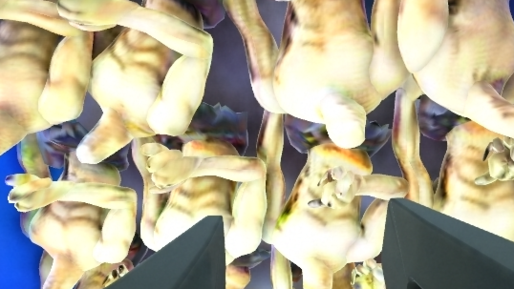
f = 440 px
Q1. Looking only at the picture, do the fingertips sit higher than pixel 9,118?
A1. No.

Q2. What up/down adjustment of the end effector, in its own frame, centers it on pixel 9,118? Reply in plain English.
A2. In the tool frame, the vertical correction needed to align with pixel 9,118 is 1.3 inches down.

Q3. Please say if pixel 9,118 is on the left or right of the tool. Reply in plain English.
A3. From the hand's current position, pixel 9,118 is to the left.

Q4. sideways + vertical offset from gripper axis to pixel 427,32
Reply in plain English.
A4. The sideways and vertical offset from the gripper's axis to pixel 427,32 is 2.0 inches to the right and 0.7 inches up.

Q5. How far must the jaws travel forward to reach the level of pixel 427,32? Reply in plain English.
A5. To be level with pixel 427,32, the gripper must still advance 4.0 inches.

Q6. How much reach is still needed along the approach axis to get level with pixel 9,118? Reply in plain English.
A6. The along-axis distance from the fingertips to pixel 9,118 works out to 5.5 inches.

